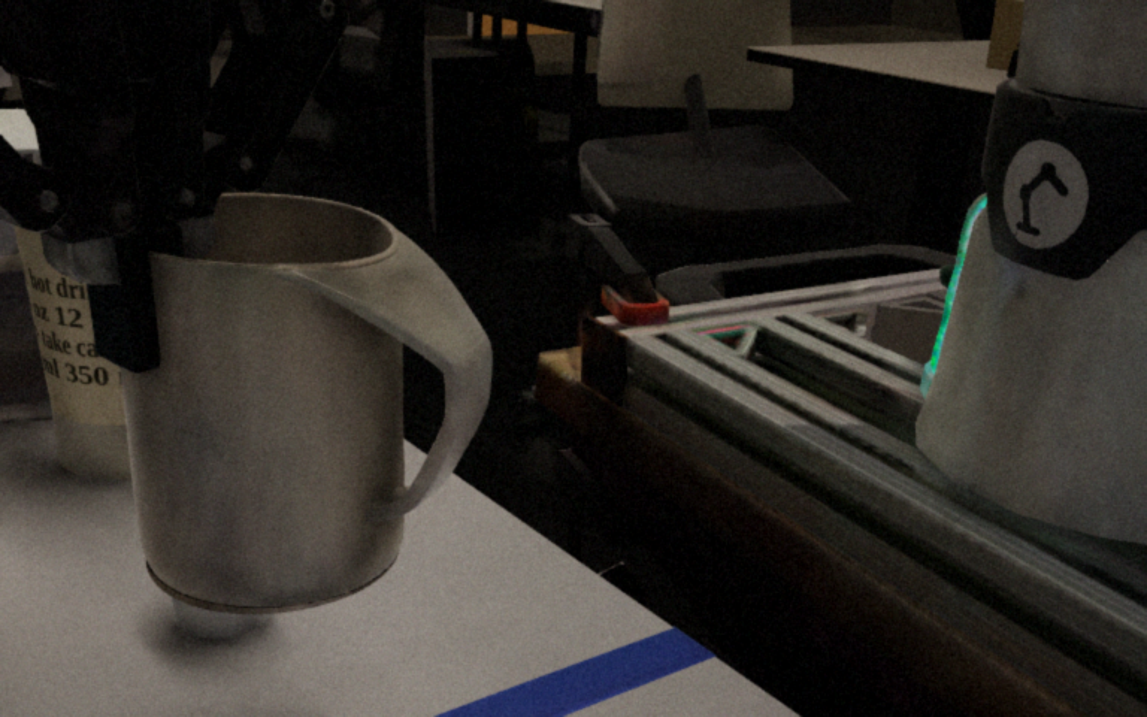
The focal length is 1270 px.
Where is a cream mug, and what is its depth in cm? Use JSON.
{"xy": [312, 469], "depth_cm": 34.4}
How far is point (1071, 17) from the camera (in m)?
0.415
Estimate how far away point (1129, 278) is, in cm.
41.5
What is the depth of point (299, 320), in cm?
32.8
